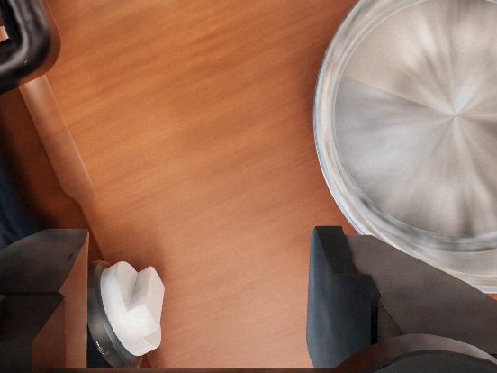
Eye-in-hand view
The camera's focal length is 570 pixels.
<question>to point at point (13, 186) how must the gripper move in left right and up down</question>
<answer>0.053 m to the left, 0.013 m up.</answer>
<question>Left/right offset of point (468, 180) with respect to the end effector?</question>
<answer>0.088 m to the right.</answer>
<question>Point (468, 180): how far in front of the fingers, along the direction the hand points?</question>
<answer>0.075 m.</answer>
<question>Relative to the claw's center line in the wrist camera, how far up or down is point (468, 180)?</question>
<answer>0.011 m up.</answer>
